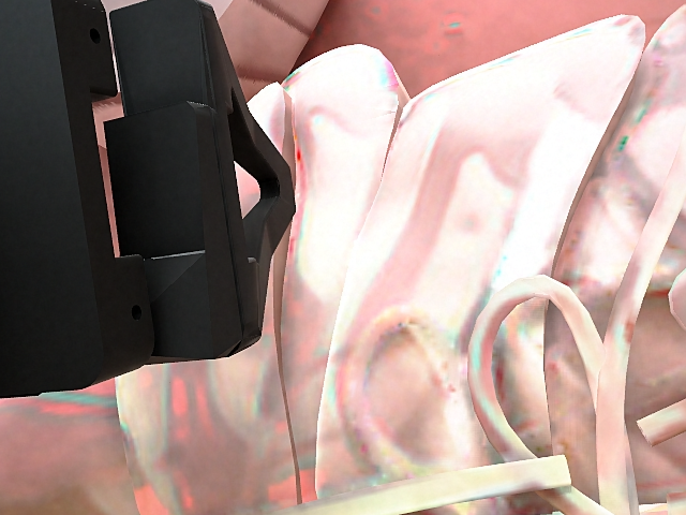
Find the real distance, not the image one, between the point at (205,311) and the point at (666,255). (in mm) Reply in plain English. Answer: A straight line from the point at (205,311) to the point at (666,255) would be 165 millimeters long.
Does the camera see the point at (353,181) from a shorter distance than the point at (205,311)? (Y/N) Answer: N
Which object, the point at (30,76) or the point at (666,255), has more distance to the camera? Reply in plain English. Answer: Of the point at (30,76) and the point at (666,255), the one farther from the camera is the point at (666,255).
What's nearer the camera in this picture, the point at (92,216) or the point at (219,171)? Reply in plain English. Answer: For the point at (92,216) versus the point at (219,171), closer to the camera is the point at (92,216).
Give me the range from the camera to the point at (137,90). (in mm) Reply in plain English. Answer: The point at (137,90) has a depth from the camera of 140 millimeters.
Between the point at (353,181) and the point at (219,171), what's the distance in mm? Reply in plain English. Answer: Measured in 3D, the distance from the point at (353,181) to the point at (219,171) is 111 millimeters.
